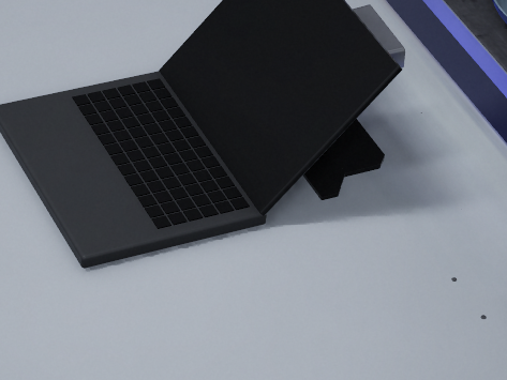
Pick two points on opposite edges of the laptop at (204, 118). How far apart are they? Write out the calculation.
Physical span ≈ 32.0 cm
Edge pixels: (48, 212), (364, 24)
Apparent span = sqrt((364 - 48)^2 + (212 - 24)^2) = 368 px
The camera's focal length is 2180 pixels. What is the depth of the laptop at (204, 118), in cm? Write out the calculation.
Depth = focal length * physical span / apparent span = 2180 * 32.0 / 368 = 189.6 cm
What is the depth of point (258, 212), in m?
1.900
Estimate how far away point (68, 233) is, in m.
1.857
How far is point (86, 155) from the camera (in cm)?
193.7
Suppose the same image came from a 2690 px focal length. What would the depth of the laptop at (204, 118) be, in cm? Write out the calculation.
Depth = focal length * physical span / apparent span = 2690 * 32.0 / 368 = 233.9 cm
